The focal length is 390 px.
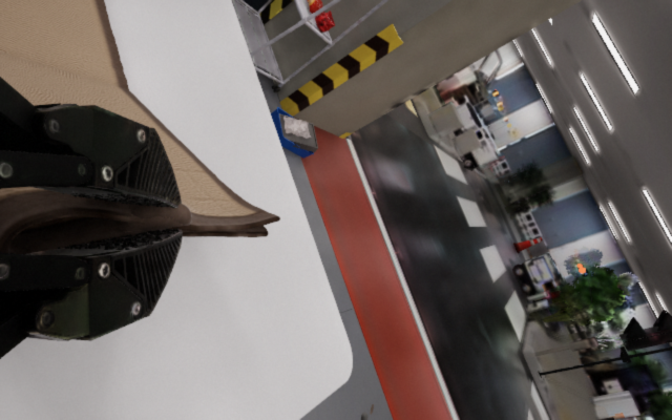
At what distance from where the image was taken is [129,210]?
0.569ft

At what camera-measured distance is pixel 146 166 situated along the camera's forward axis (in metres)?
0.150

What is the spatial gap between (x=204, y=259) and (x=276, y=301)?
0.321 feet

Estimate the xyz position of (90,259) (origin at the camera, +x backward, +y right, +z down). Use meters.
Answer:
(-0.118, -0.073, 0.015)

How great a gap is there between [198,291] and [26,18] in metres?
0.247

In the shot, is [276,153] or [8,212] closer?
[8,212]

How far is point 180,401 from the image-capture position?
0.287m

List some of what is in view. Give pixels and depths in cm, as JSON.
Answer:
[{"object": "rack", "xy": [309, 19], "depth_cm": 193.2}]

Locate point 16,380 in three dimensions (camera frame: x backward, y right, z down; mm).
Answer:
(-215, -175, 93)

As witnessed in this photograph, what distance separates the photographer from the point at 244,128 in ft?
1.639

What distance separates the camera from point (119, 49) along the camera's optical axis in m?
0.375

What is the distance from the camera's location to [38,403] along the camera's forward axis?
21.9 centimetres

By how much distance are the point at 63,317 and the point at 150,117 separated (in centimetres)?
25.7

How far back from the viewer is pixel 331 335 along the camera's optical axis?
47.8 centimetres

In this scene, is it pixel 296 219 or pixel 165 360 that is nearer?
pixel 165 360

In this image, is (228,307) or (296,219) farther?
(296,219)

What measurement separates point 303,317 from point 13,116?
15.07 inches

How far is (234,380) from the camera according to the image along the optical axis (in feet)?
1.097
